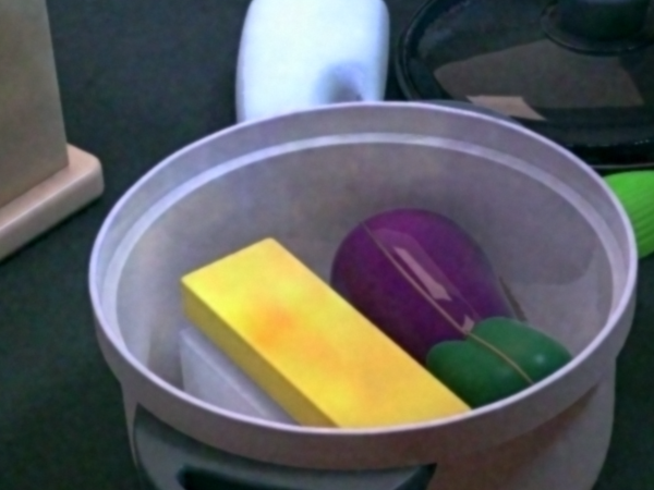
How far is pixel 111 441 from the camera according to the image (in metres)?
0.492

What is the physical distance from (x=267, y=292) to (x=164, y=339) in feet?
0.112

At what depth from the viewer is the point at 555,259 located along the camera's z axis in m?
0.488

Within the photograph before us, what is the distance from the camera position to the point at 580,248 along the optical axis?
476 mm

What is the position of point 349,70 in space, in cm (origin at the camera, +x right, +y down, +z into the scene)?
(0.6, -4.8, 57.5)

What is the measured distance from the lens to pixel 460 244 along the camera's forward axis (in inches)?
19.11

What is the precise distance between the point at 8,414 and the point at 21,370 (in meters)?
0.016

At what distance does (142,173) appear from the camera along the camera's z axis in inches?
22.78

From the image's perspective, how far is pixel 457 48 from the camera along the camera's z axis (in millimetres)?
598

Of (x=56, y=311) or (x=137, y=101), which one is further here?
(x=137, y=101)

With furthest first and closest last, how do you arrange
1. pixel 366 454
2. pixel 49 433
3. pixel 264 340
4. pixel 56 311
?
pixel 56 311, pixel 49 433, pixel 264 340, pixel 366 454

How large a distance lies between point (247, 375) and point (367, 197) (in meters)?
0.062

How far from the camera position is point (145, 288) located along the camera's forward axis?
0.479 meters

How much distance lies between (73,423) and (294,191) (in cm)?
7.6

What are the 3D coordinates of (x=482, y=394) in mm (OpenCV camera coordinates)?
(33, 31, 444)

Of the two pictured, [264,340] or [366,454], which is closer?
[366,454]

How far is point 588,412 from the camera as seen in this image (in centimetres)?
43.8

